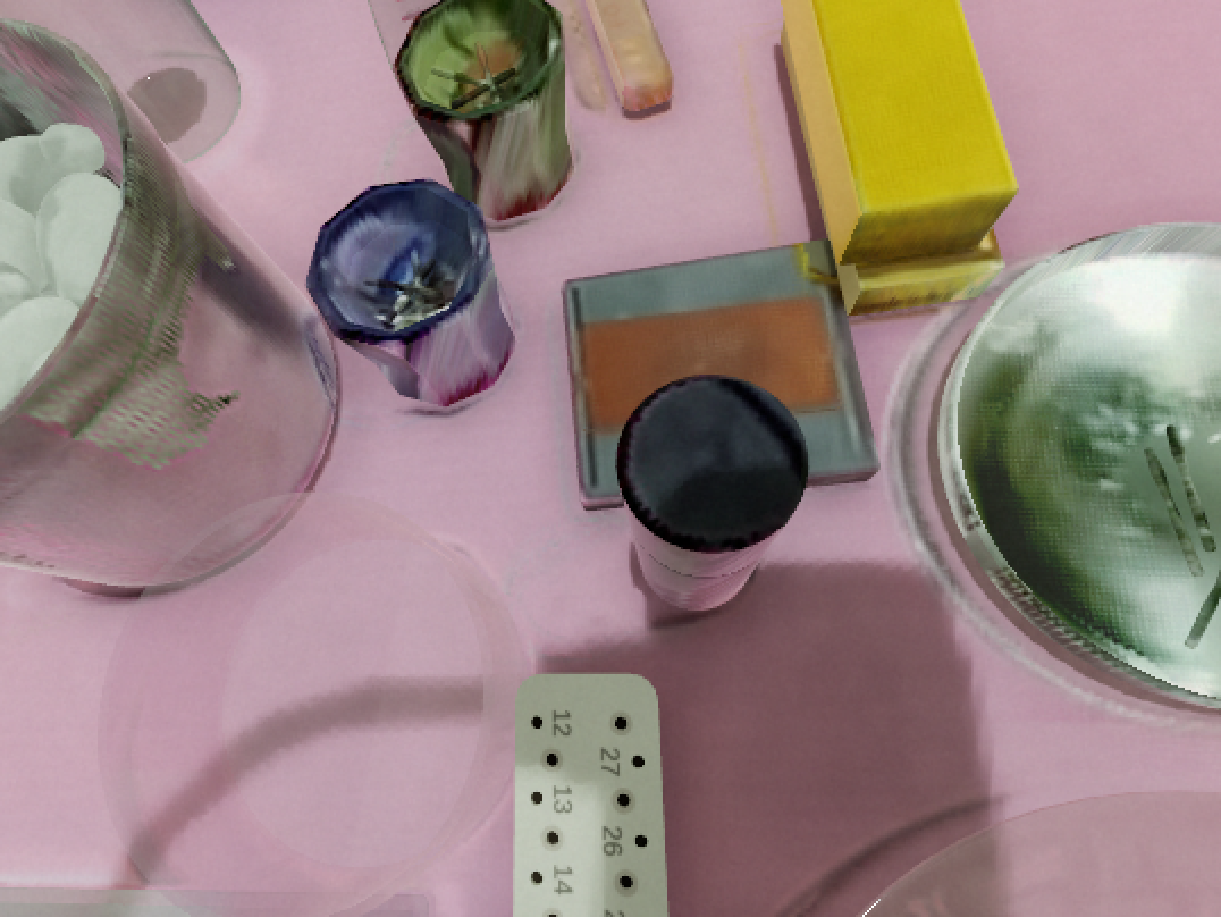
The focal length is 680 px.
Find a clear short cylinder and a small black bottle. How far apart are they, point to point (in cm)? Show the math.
Clear short cylinder: pixel (234, 779), depth ≈ 11.8 cm
Small black bottle: pixel (693, 446), depth ≈ 6.8 cm
Gap across the image ≈ 8.7 cm
Depth gap = 11.8 - 6.8 = 5.0 cm
Total distance = √(gap across the image² + depth gap²) = √(8.7² + 5.0²) = 10.0 cm
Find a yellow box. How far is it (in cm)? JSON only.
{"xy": [915, 141], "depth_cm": 10.5}
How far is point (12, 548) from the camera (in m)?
0.097
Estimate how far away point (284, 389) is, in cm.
11.7
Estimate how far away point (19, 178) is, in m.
0.112
